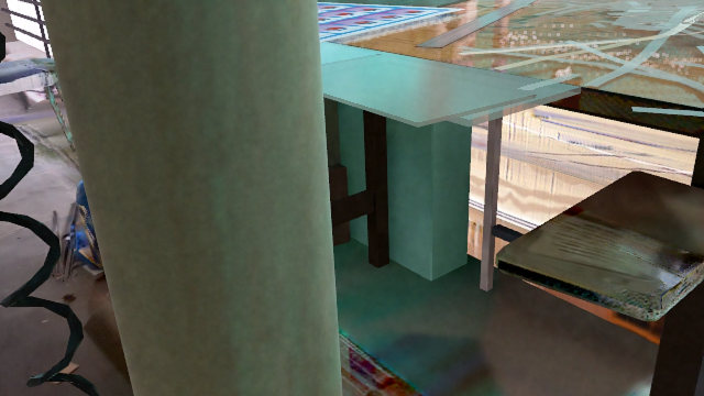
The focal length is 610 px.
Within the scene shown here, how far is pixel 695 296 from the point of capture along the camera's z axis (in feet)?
2.022

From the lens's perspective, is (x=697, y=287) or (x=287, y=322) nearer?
(x=287, y=322)

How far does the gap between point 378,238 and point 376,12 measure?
901mm

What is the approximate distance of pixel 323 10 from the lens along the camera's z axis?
966mm

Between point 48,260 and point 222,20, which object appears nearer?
point 222,20

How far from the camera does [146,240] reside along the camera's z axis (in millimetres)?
342

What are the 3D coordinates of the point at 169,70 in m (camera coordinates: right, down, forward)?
(-0.091, -0.063, 0.301)

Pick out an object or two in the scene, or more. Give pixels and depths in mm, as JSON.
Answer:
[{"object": "long steel ruler", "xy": [449, 35], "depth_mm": 699}, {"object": "dark rectangular slab", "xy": [602, 235], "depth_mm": 493}, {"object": "translucent rectangular sheet", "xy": [326, 50], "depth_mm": 647}]

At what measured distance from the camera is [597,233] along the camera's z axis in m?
0.497

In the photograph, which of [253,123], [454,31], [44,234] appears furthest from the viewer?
[454,31]

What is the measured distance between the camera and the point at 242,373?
0.379 m

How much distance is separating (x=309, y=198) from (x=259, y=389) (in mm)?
128

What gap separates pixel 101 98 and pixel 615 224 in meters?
0.410

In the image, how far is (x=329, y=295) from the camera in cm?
41.9

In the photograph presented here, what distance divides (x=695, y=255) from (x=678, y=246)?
0.051ft

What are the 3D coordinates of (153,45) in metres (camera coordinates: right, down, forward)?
(-0.097, -0.074, 0.296)

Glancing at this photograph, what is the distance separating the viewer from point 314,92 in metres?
0.360

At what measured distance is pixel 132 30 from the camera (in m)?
0.293
